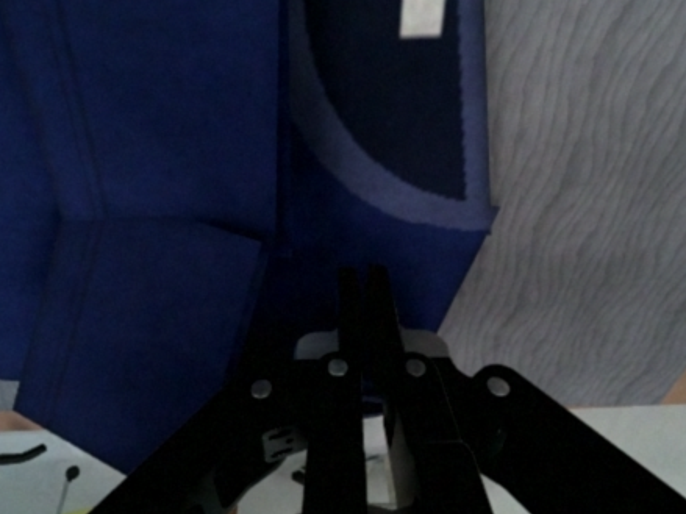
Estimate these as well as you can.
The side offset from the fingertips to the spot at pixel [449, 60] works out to 2.5 centimetres right.
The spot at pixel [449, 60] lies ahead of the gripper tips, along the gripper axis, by 2.4 centimetres.
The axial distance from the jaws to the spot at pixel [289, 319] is 2.2 centimetres.
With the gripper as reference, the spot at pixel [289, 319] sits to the left.
